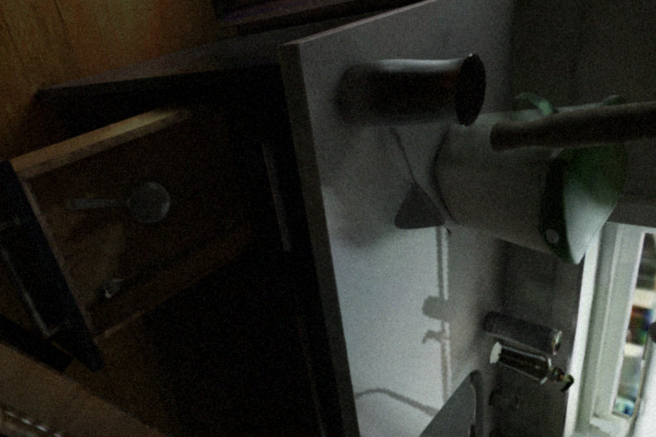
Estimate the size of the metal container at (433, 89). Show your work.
True size ≈ 17.5 cm
Edges: (338, 91), (484, 90)
Size in the image = √((484 - 338)² + (91 - 90)²) = 146 px
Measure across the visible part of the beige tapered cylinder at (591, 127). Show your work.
True size ≈ 3.8 cm
Edges: (589, 108), (593, 145)
Size in the image = √((593 - 589)² + (145 - 108)²) = 37 px
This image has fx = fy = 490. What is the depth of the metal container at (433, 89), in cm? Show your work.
Depth = focal length · true size / size in the image = 490 · 17.5 / 146 = 58.7 cm
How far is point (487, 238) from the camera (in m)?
1.088
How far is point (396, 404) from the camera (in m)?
0.951
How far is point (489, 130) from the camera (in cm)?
79.1
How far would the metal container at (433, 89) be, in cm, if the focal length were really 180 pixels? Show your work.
Depth = focal length · true size / size in the image = 180 · 17.5 / 146 = 21.6 cm
